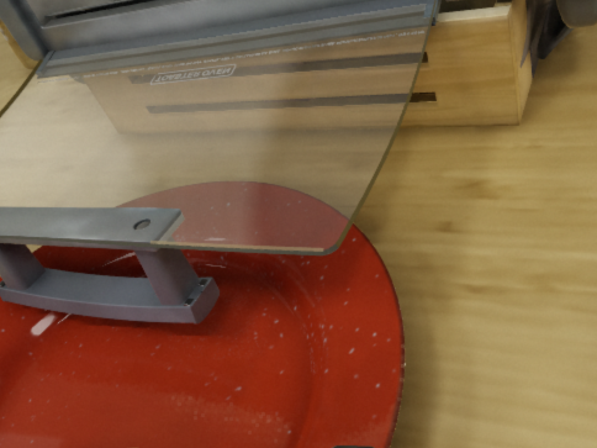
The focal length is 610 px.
[request] Tell me the distance from the viewpoint to the spot at pixel (x=318, y=389). Answer in mm. Format: JSON
[reply] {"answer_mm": 240}
[request] Of the spot at pixel (x=226, y=364) and the spot at pixel (x=433, y=156), is the latter farther from the camera? Format: JSON
[reply] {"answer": true}
[request] distance from camera to the spot at pixel (x=487, y=343) in mm? Format: JSON
[reply] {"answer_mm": 243}
[request] At what distance from the camera does the spot at pixel (x=27, y=302) appear in mm? Format: JSON
[reply] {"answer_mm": 323}
